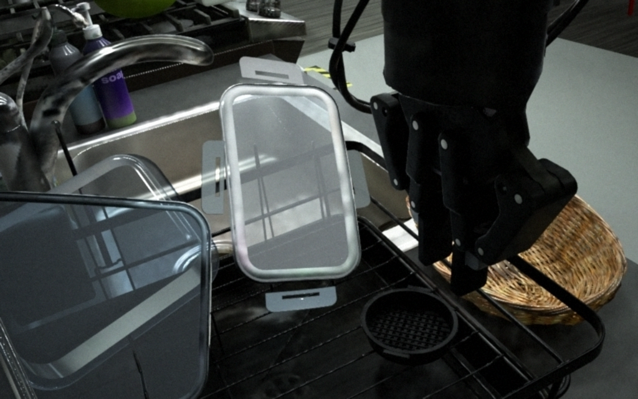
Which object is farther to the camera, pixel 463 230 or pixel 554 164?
pixel 463 230

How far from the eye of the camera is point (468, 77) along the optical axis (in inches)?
9.30

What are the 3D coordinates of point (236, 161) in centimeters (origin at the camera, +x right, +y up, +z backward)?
(-7.1, 3.3, -48.7)

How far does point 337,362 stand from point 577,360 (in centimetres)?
20.5

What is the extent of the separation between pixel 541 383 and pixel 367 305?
16.6 centimetres

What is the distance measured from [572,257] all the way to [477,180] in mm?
298

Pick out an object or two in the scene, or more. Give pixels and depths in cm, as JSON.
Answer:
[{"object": "curved grey tube", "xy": [21, 61], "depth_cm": 59.3}, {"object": "tap spout", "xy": [71, 76], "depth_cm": 63.0}, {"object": "plastic lid", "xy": [291, 128], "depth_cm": 50.9}, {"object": "filter cap", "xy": [445, 318], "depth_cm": 43.3}]

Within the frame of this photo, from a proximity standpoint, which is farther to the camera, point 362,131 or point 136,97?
point 136,97

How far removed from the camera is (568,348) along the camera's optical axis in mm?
459

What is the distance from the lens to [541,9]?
0.755 ft

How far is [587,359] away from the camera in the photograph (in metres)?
0.302

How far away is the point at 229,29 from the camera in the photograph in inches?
45.74

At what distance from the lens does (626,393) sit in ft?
1.368

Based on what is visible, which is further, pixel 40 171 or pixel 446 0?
pixel 40 171

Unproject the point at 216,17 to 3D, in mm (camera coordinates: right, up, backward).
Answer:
(-232, 412, -1277)

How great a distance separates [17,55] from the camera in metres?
1.322

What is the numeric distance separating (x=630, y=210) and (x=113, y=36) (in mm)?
1788

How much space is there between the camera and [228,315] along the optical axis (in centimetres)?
51.5
